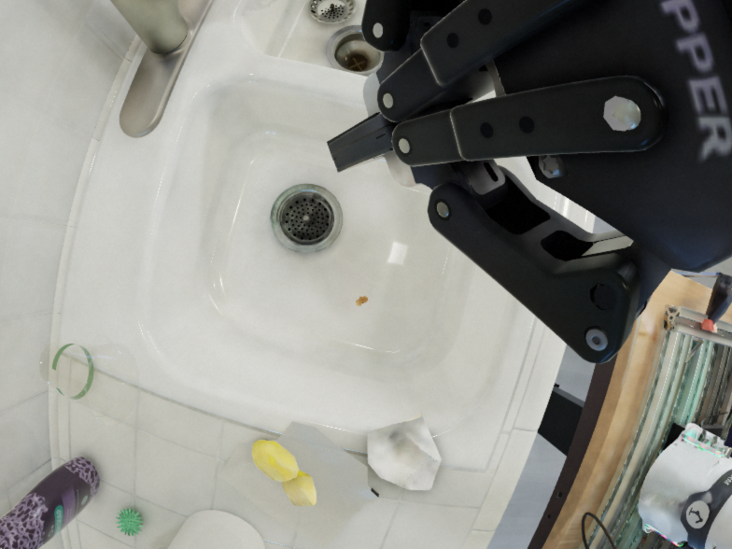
Depth-wise, of the wrapper near (349, 481) and the faucet near (158, 6), the nearer is the faucet.
The real-world distance between the crumpled white sheet near (388, 457) and the purple dish soap bottle near (84, 483) is approximately 39.4cm.
In camera coordinates, the purple dish soap bottle near (84, 483) has a depth of 34.1cm.
The crumpled white sheet near (388, 457) appears at a camera distance of 39.1cm.
For the surface at (432, 115) versus the surface at (42, 524), closer to the camera is the surface at (432, 115).
A string stretched from the clear cup near (96, 371) to the faucet near (158, 6) would measure 41.8cm.
